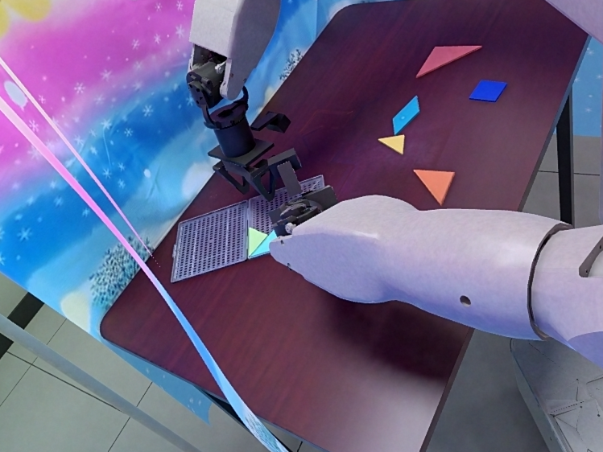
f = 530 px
In this image, the depth of the perforated tray at (246, 211) is roughly 0.967 m.
Judging by eye, the orange triangle at (437, 186) is 0.834 m from the camera.
Measured from the camera, the large pink triangle at (435, 59) is 1.051 m away.
Judging by eye, the dark blue square at (490, 89) is 0.934 m from the camera.
Looking at the point at (188, 305) and the point at (84, 442), the camera sits closer to the point at (188, 305).
The vector from the dark blue square at (490, 89) to the perforated tray at (246, 211) has a length of 0.481 m.
